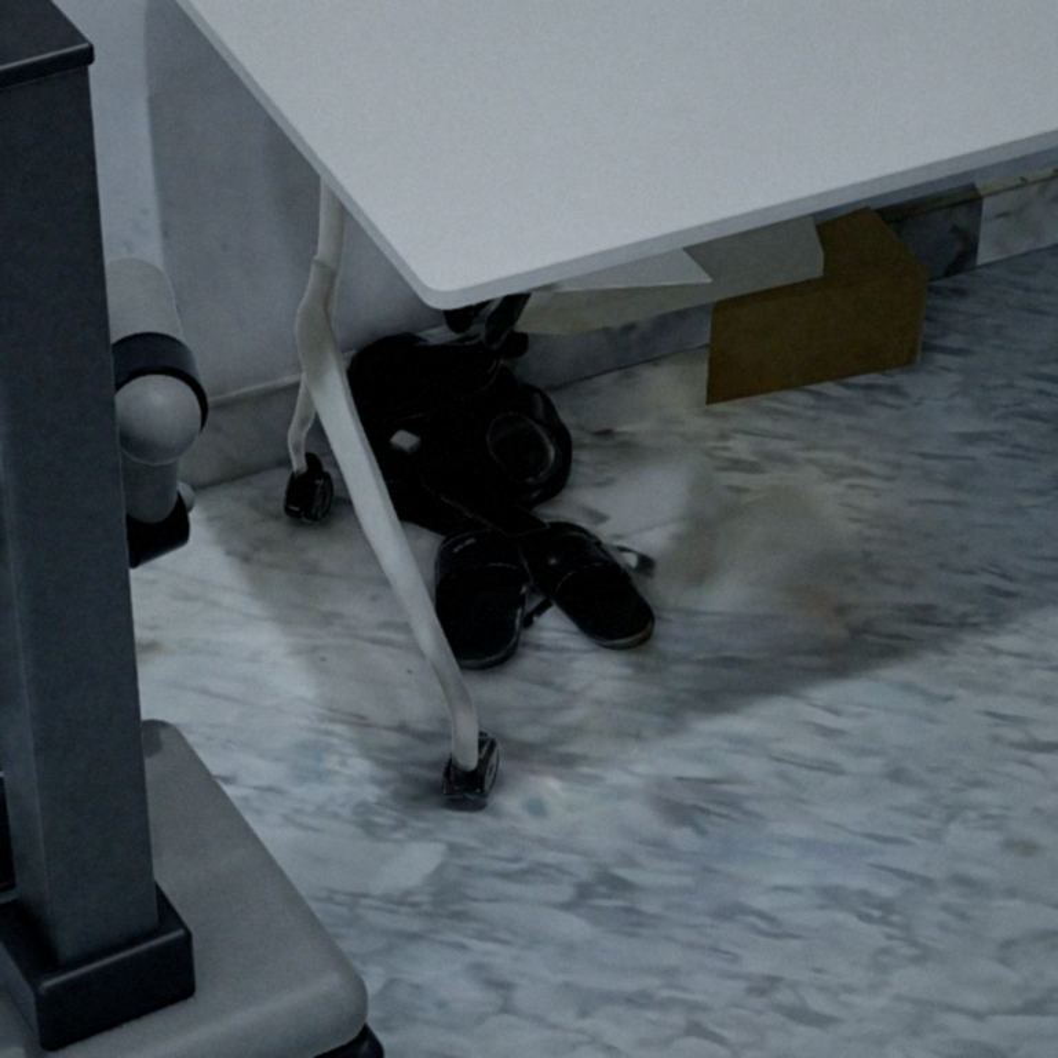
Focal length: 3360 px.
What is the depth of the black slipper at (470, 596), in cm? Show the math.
Actual size ≈ 10.8 cm
Opposite edges: (435, 598), (527, 595)
Size in pixels = √((527 − 435)² + (598 − 595)²) = 92 px
Depth = focal length × actual size ÷ size in pixels = 3360 × 10.8 ÷ 92 = 394.4 cm
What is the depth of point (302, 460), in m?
3.991
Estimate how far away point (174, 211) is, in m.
3.895
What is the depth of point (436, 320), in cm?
416.9
